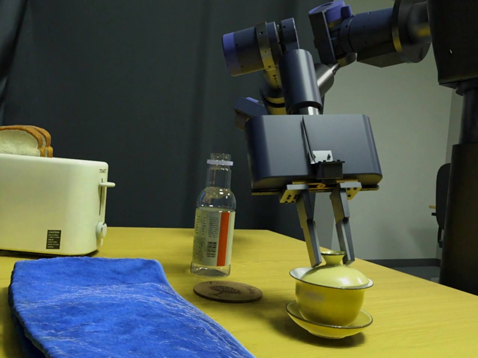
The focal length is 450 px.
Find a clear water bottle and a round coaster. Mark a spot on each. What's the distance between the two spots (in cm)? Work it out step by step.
Clear water bottle: pixel (205, 264), depth ≈ 67.7 cm
Round coaster: pixel (234, 290), depth ≈ 61.0 cm
Difference across the image ≈ 5.0 cm
Depth difference = 67.7 - 61.0 = 6.7 cm
Distance = √(difference across the image² + depth difference²) = √(5.0² + 6.7²) = 8.4 cm
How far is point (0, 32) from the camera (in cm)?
116.0
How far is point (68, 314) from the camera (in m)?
0.38
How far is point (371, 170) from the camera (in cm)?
52.0
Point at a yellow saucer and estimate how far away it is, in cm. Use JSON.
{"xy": [336, 333], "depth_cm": 45.1}
